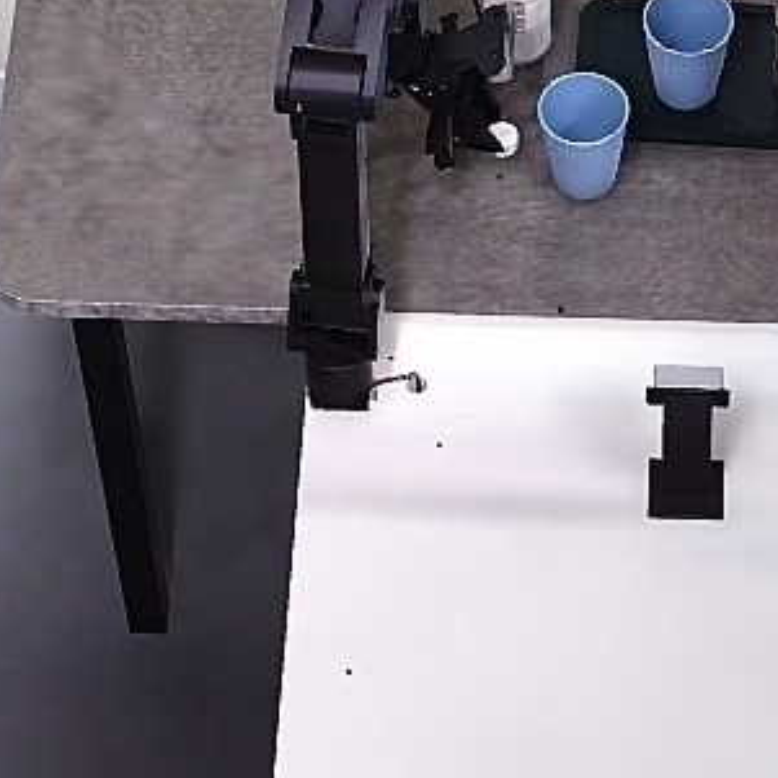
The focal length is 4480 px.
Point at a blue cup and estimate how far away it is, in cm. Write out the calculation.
Position in the image: (593, 99)
Edges: (584, 73), (584, 198)
Apparent size = 198 - 73 = 125 px
Real size ≈ 11.9 cm
Distance = focal length * real size / apparent size = 4480 * 11.9 / 125 = 426.5 cm
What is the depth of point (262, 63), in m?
4.256
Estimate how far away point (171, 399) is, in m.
4.927
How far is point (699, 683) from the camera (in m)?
3.800
